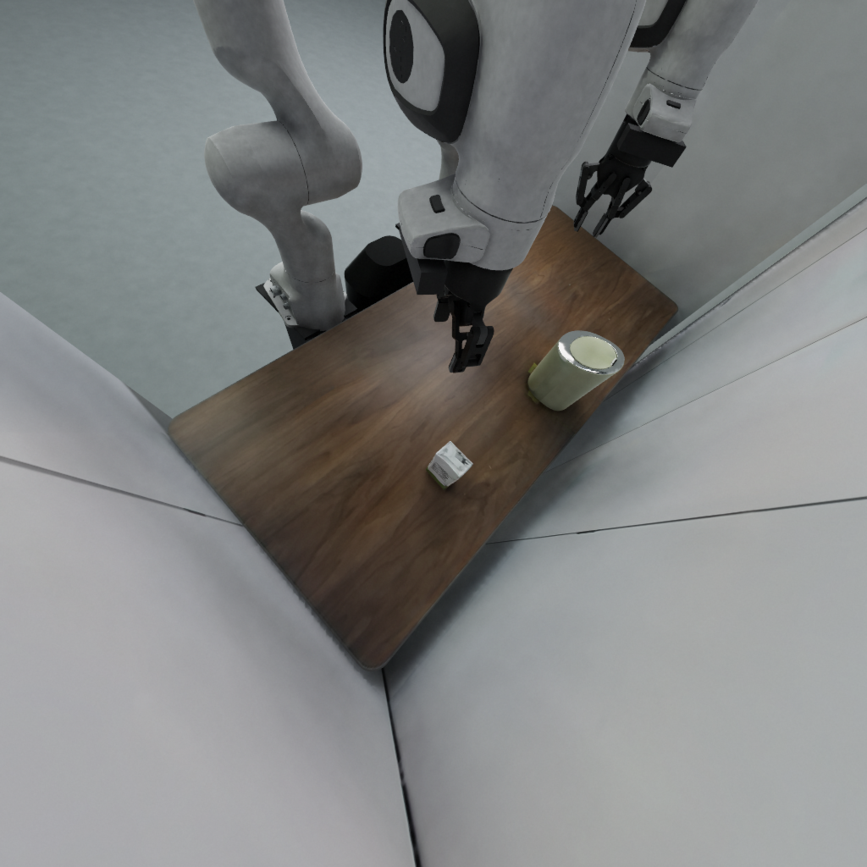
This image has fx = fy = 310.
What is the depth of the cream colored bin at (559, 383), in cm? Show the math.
Actual size ≈ 13.1 cm
Opposite edges: (556, 343), (590, 391)
Apparent size = sqrt((590 - 556)^2 + (391 - 343)^2) = 59 px
Distance from the camera = focal length * actual size / apparent size = 310 * 13.1 / 59 = 68.8 cm
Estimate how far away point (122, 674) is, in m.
0.148
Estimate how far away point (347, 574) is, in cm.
54.5
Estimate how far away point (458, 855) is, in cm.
22.5
